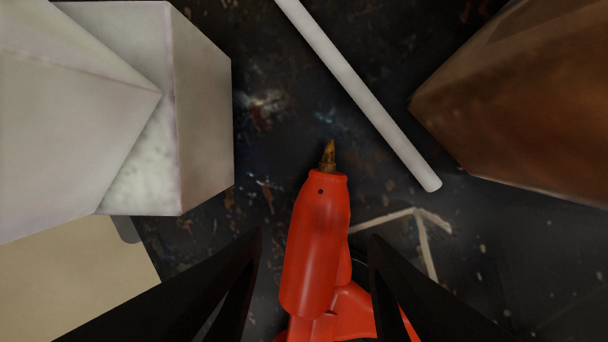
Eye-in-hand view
Prompt: I'd like the distance from the camera to the white glue stick at (350, 77). Answer in a sentence.
Response: The z-distance from the camera to the white glue stick at (350, 77) is 137 millimeters.

Prompt: How distant is the white block at (166, 153) from the white glue stick at (350, 77)? Answer in a sentence.
Response: The white glue stick at (350, 77) and the white block at (166, 153) sit about 103 millimeters from each other.

Prompt: I'd like to know the distance between the spot at pixel (533, 208) and the spot at pixel (606, 292). Reply in plain English.
Response: Straight-line distance, the spot at pixel (533, 208) to the spot at pixel (606, 292): 75 millimeters.

